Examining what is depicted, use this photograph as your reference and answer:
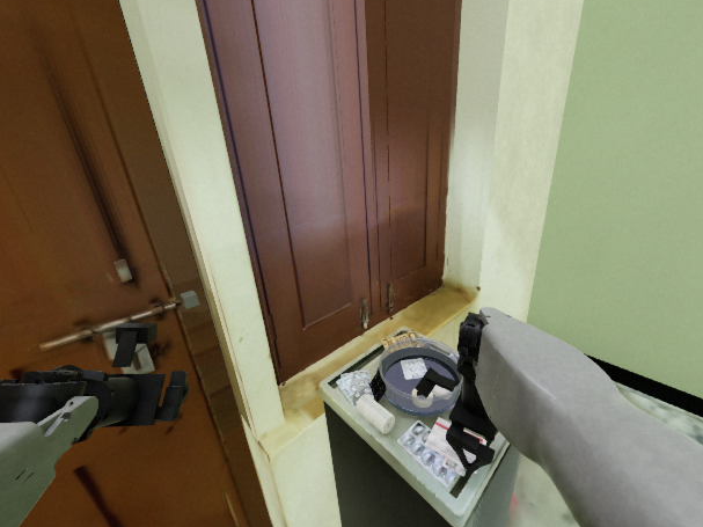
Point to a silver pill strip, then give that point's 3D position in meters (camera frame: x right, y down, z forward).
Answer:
[350, 382], at (0.007, 0.279, 0.665)

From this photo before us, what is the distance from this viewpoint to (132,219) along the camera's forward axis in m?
0.553

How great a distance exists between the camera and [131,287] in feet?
1.898

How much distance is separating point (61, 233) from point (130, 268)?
0.347 feet

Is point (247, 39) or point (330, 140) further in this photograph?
point (330, 140)

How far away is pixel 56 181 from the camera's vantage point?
483 millimetres

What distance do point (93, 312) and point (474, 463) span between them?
0.703 m

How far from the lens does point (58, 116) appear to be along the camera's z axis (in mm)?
467

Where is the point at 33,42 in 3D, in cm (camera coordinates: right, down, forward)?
(-44.6, -31.6, 43.4)

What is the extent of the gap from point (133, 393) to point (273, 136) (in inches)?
22.68

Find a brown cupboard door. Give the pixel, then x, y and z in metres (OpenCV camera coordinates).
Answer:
[314,202], at (-0.090, -0.168, 0.774)

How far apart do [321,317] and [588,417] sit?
2.429ft

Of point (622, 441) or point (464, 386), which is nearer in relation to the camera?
point (622, 441)

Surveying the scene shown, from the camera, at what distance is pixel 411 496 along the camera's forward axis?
50.5cm

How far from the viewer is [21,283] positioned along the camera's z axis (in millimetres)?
489

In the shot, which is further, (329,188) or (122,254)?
(329,188)

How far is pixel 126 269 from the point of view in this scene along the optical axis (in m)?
0.548

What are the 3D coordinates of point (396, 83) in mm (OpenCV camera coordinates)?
(151, -554, 850)

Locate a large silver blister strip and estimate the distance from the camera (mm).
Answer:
(408, 443), 518 mm

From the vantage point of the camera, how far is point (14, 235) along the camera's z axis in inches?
18.57

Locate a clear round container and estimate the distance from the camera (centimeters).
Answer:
[393,393], 58.5 centimeters
